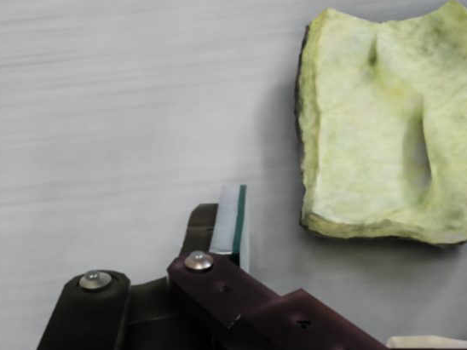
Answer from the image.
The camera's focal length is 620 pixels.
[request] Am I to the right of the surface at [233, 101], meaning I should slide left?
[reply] Yep.
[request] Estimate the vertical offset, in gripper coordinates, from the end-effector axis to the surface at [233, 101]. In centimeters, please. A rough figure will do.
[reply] For the arm to point straight at the surface at [233, 101], its up/down shift in the gripper's frame is 2 cm up.
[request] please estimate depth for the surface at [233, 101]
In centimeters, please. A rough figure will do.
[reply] The camera depth at the surface at [233, 101] is 19 cm.
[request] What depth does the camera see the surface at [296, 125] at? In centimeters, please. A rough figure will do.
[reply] Along the camera's viewing axis, the surface at [296, 125] is 18 cm out.
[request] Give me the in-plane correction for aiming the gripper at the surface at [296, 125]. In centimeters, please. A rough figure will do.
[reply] Lining up the fingers on the surface at [296, 125] means moving them 3 cm to the left and 2 cm up.
